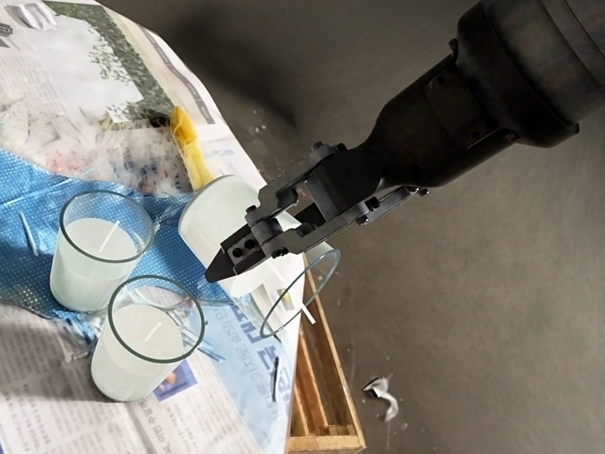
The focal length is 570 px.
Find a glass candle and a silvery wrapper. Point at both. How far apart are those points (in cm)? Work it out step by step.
Glass candle: pixel (150, 325), depth ≈ 42.5 cm
Silvery wrapper: pixel (40, 17), depth ≈ 68.0 cm
Difference in the image plane ≈ 38.0 cm
Depth difference = 68.0 - 42.5 = 25.5 cm
Total distance = √(difference in the image plane² + depth difference²) = √(38.0² + 25.5²) = 45.8 cm
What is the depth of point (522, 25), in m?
0.211
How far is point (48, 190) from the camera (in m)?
0.521
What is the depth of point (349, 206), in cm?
25.2
